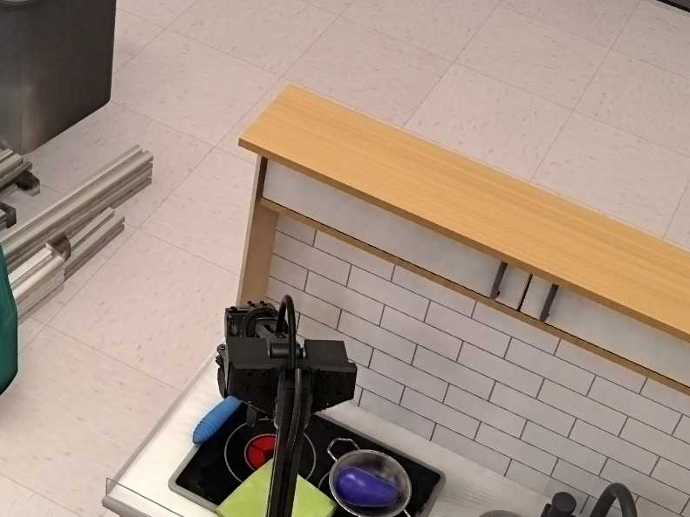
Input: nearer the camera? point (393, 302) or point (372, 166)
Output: Point (372, 166)
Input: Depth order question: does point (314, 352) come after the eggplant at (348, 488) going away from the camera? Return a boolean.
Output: False
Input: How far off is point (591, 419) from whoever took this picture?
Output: 4.7 ft
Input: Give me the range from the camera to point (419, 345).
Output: 4.9 ft
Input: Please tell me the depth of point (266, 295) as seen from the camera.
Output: 5.1 ft
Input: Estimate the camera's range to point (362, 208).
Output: 4.3 ft
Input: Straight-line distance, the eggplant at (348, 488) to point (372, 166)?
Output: 1.3 ft
